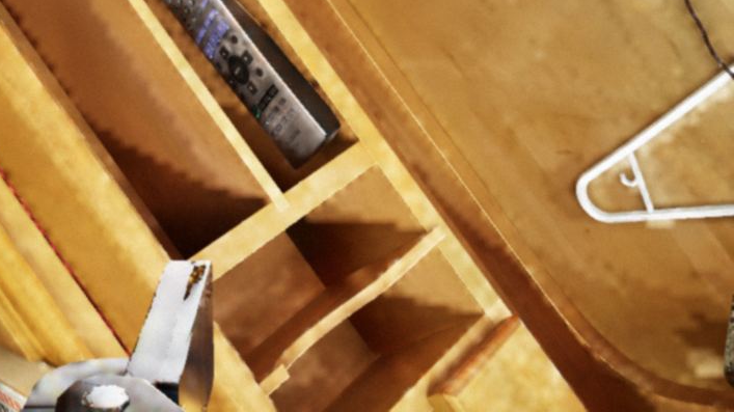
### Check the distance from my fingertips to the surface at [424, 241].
roughly 44.4 centimeters

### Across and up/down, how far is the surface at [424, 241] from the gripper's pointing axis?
5.7 centimeters to the right / 17.0 centimeters down

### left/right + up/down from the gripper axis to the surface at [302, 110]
1.9 centimeters to the left / 9.2 centimeters down

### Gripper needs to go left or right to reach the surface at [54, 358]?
left

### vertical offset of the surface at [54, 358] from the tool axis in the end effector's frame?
15.0 centimeters down

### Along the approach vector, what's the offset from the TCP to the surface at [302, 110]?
roughly 43.9 centimeters

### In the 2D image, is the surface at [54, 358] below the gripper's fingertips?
yes

